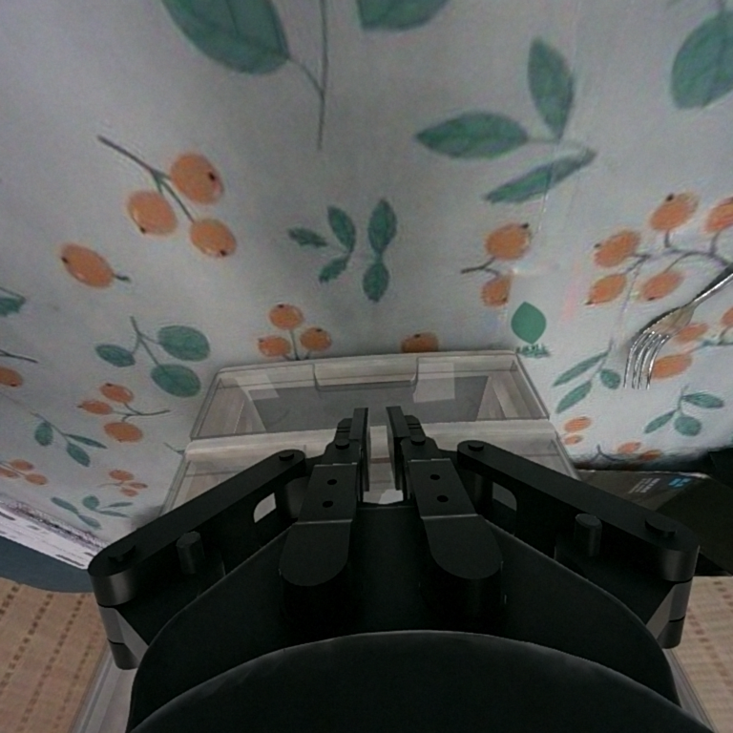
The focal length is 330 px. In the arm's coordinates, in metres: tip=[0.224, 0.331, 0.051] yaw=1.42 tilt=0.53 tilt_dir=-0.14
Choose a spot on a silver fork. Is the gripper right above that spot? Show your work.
Silver fork: at (661, 328)
Spot straight below the gripper: (371, 324)
Gap right in the picture ≈ 0.191 m
Gap up in the picture ≈ -0.015 m
Picture right, in the arm's axes = (cos(yaw), sin(yaw)) = (cos(1.42), sin(1.42)) = (0.150, 0.989)
Picture up, in the arm's axes = (-sin(yaw), cos(yaw)) = (-0.989, 0.150)
Move = gap right × picture right + gap up × picture up = 0.191 × (0.150, 0.989) + (-0.015) × (-0.989, 0.150) = (0.043, 0.187) m
Target = tip + move = (0.224, 0.331) + (0.043, 0.187) = (0.267, 0.518) m
Length of the move = √(0.043² + 0.187²) = 0.192 m
Lined up (within 0.02 m)? 0.192 ≥ 0.02, so no
